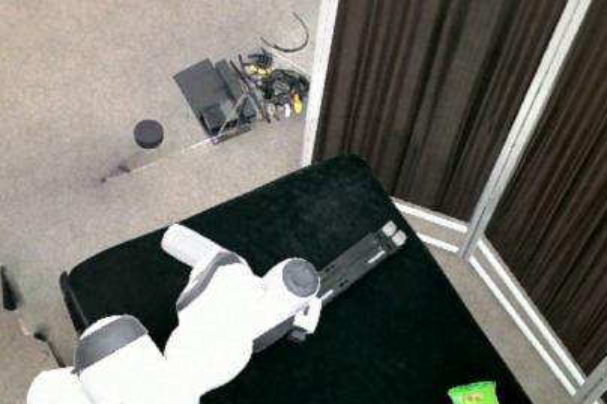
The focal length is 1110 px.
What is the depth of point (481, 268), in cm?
317.2
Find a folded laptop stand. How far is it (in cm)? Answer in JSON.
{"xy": [346, 275], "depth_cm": 232.6}
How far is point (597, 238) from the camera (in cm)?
256.9
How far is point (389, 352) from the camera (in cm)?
226.2
